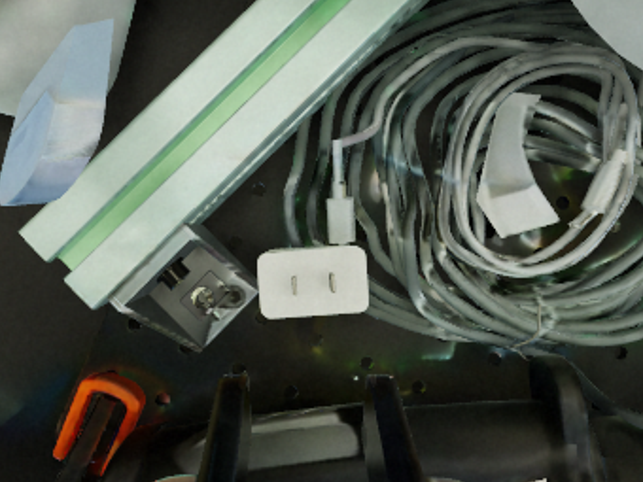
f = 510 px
Prompt: What is the depth value of point [261, 72], in inches?
Response: 7.7

Prompt: What is the depth value of point [125, 16], in inches?
Response: 7.9

Prompt: What is the depth value of the white charger @ [345, 275], in inches?
Response: 7.0

Prompt: What is the depth value of point [108, 358], in inches?
Response: 8.7

Prompt: What is the depth value of point [390, 477], in inches?
Response: 3.9

